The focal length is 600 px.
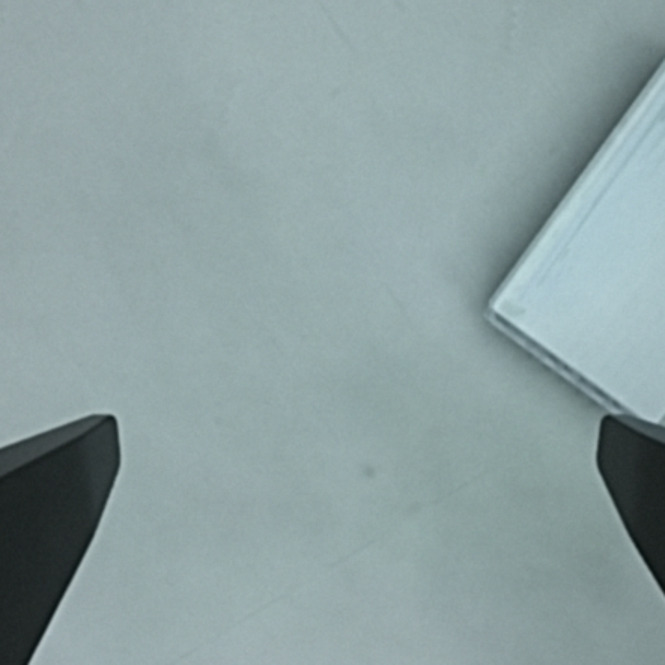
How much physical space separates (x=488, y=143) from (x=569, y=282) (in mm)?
51

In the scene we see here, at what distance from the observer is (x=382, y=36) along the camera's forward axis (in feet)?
0.60

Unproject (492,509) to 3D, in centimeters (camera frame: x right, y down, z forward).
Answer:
(5.6, 6.1, 21.2)

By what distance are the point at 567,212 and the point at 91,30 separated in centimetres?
16.5

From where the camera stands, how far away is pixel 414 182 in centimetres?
19.2

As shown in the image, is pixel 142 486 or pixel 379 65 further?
pixel 142 486

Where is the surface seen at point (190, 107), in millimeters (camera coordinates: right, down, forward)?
(-48, -76, 196)

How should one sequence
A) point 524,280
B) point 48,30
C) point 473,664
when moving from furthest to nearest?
point 473,664, point 48,30, point 524,280

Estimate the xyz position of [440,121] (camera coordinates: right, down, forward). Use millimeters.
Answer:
(34, -68, 187)

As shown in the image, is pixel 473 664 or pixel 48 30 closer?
pixel 48 30

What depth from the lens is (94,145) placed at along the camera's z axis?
7.99 inches

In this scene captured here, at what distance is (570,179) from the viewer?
0.19 m

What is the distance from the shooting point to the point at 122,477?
227 mm

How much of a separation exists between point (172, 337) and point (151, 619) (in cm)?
11.3

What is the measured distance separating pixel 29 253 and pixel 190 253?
60 mm

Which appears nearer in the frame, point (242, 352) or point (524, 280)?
point (524, 280)

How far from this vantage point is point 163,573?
23.4cm

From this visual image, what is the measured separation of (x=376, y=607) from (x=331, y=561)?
2.4 centimetres

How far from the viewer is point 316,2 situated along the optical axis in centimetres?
18.5

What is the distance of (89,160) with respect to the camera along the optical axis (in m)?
0.20

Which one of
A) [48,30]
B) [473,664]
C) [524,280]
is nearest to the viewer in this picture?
[524,280]

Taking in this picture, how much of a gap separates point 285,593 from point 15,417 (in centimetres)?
12.2

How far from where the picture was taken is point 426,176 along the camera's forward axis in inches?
7.54
